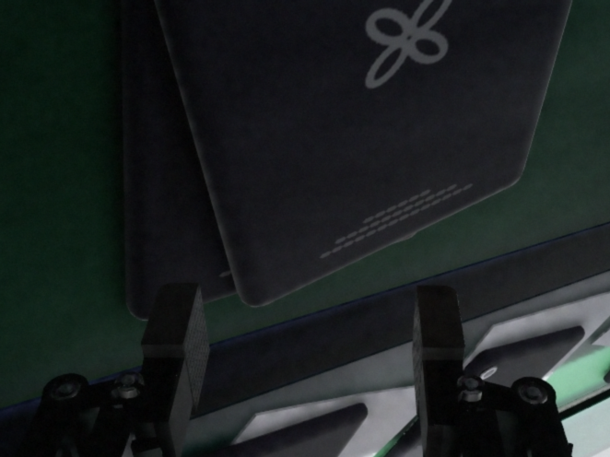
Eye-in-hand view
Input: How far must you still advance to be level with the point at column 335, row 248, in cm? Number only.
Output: 10.5
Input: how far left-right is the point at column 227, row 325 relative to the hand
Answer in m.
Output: left 0.042
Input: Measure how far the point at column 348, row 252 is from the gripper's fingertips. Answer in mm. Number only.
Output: 125
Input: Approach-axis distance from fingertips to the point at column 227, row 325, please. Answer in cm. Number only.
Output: 12.2
